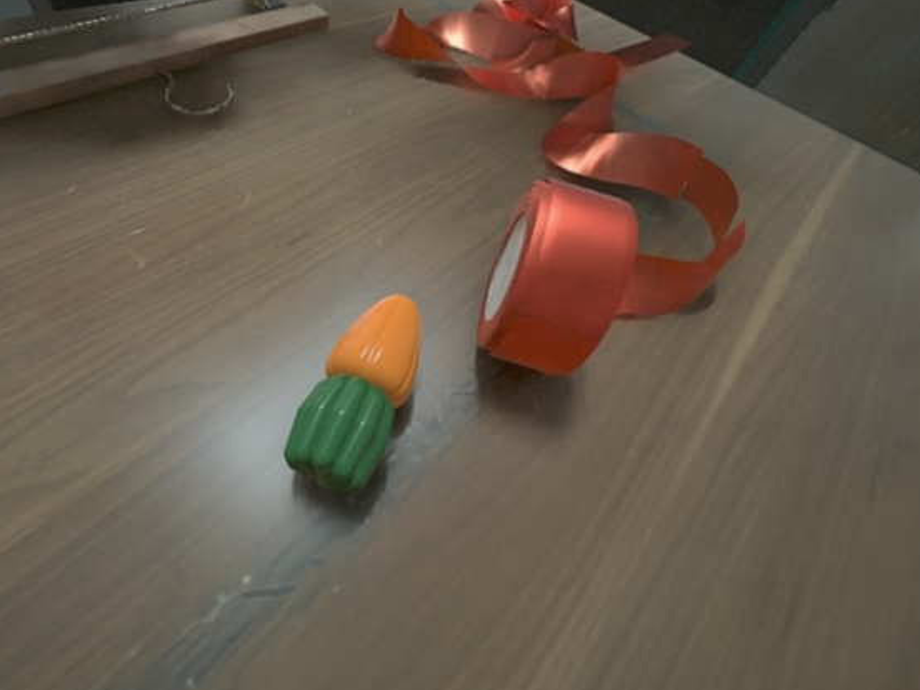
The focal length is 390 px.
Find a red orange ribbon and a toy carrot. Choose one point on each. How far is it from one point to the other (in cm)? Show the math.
Red orange ribbon: pixel (579, 257), depth ≈ 14.5 cm
Toy carrot: pixel (340, 450), depth ≈ 13.8 cm
Gap in the image plane ≈ 11.2 cm
Depth gap = 14.5 − 13.8 = 0.7 cm
Distance = √(gap in the image plane² + depth gap²) = √(11.2² + 0.7²) = 11.2 cm
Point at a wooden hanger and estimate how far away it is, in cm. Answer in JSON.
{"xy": [2, 89], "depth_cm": 24.7}
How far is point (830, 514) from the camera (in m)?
0.191
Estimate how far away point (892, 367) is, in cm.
25.2
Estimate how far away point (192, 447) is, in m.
0.164
